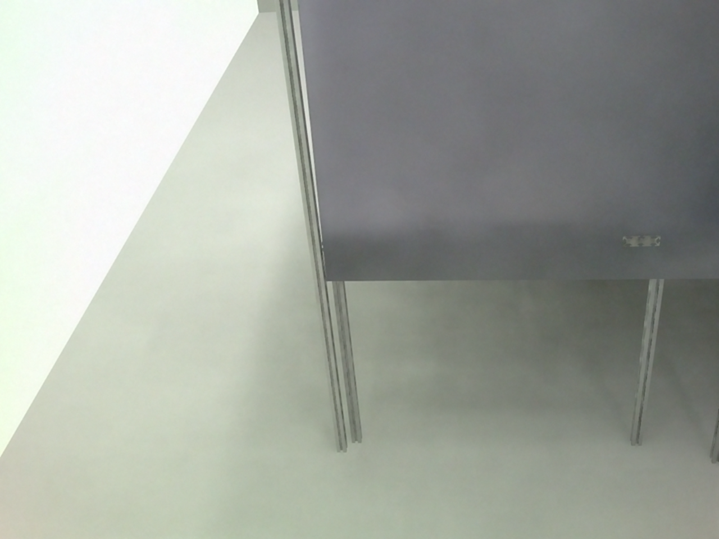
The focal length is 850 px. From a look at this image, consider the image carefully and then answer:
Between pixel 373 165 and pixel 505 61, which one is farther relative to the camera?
pixel 373 165

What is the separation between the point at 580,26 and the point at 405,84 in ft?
1.32

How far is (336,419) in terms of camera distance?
255.6 centimetres

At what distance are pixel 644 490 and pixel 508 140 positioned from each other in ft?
3.62

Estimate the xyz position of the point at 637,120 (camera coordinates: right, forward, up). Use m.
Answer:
(0.633, 1.943, 0.339)

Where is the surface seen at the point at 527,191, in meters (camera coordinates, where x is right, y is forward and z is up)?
(0.408, 2.073, 0.189)

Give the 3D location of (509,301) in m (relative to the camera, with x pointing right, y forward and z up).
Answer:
(0.564, 3.198, -0.121)

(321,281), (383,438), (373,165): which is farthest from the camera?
(383,438)

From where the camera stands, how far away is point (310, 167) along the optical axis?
2.10 meters

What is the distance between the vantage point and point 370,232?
7.178ft

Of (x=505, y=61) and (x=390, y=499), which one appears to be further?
(x=390, y=499)

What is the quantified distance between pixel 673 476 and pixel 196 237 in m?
2.24

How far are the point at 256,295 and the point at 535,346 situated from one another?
110.9 cm

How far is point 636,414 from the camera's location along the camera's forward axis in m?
2.47

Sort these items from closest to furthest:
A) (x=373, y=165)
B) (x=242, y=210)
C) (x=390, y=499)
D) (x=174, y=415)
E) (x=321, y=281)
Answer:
(x=373, y=165)
(x=321, y=281)
(x=390, y=499)
(x=174, y=415)
(x=242, y=210)

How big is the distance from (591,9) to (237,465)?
5.411 ft

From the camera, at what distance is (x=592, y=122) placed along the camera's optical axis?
6.416 feet

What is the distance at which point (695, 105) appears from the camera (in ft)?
6.26

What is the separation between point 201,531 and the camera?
2.41 metres

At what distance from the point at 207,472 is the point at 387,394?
632 mm

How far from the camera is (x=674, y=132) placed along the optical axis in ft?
6.39

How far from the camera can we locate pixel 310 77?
196.7 cm

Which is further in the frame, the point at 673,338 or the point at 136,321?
the point at 136,321
